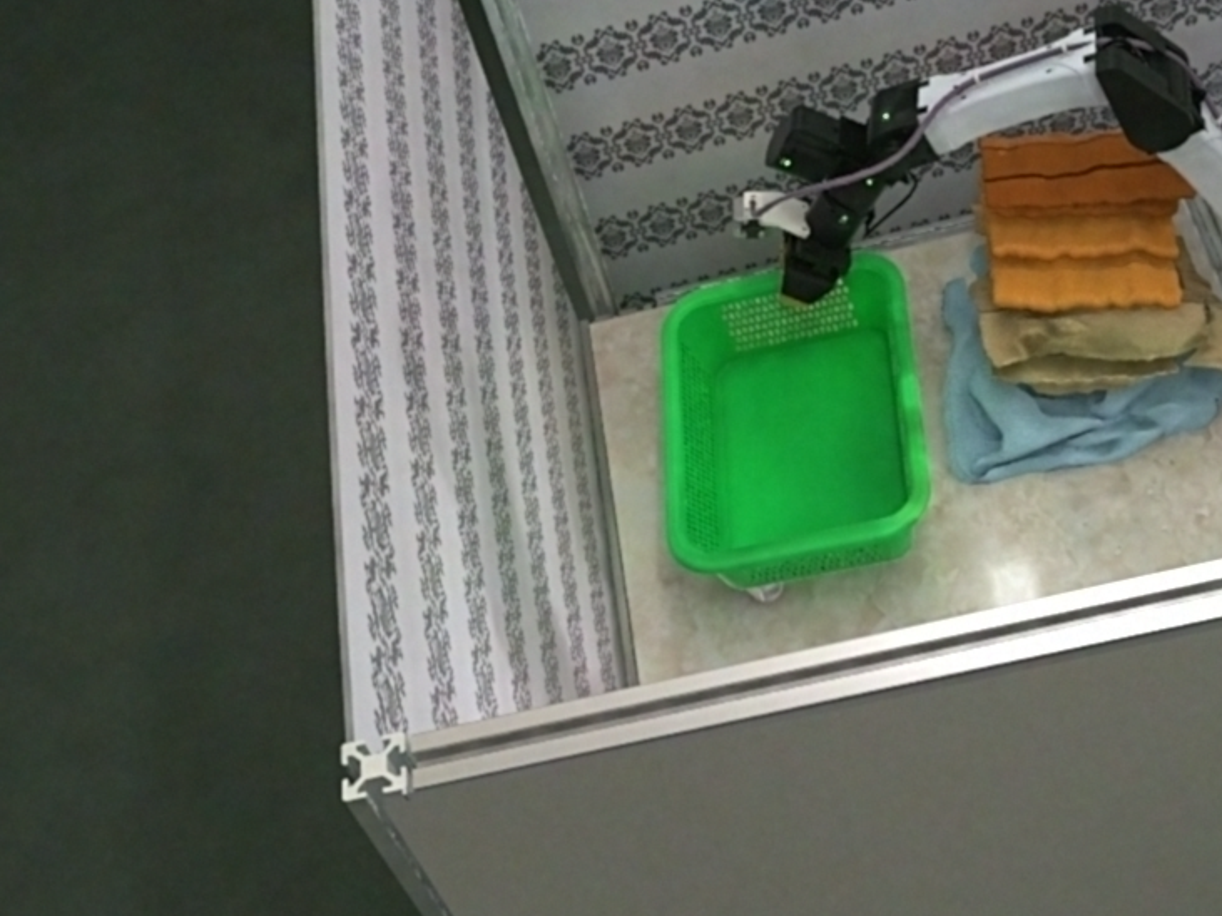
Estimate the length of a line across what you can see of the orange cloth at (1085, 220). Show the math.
Actual size: about 19.5 cm
Edge pixels: (984, 222), (1171, 219)
Size in pixels = sqrt((1171 - 984)^2 + (222 - 219)^2) = 187 px
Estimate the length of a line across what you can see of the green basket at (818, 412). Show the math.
Actual size: about 26.9 cm
Edge pixels: (664, 438), (921, 405)
Size in pixels = sqrt((921 - 664)^2 + (438 - 405)^2) = 259 px
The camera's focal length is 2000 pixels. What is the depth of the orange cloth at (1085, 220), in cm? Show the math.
Depth = focal length * actual size / size in pixels = 2000 * 19.5 / 187 = 208.6 cm
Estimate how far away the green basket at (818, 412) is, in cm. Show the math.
Depth = focal length * actual size / size in pixels = 2000 * 26.9 / 259 = 207.7 cm
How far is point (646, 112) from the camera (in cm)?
223.9
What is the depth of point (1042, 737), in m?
0.929
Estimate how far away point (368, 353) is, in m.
1.218
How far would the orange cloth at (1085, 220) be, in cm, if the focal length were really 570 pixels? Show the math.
Depth = focal length * actual size / size in pixels = 570 * 19.5 / 187 = 59.4 cm
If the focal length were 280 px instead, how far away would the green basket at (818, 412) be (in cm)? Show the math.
Depth = focal length * actual size / size in pixels = 280 * 26.9 / 259 = 29.1 cm
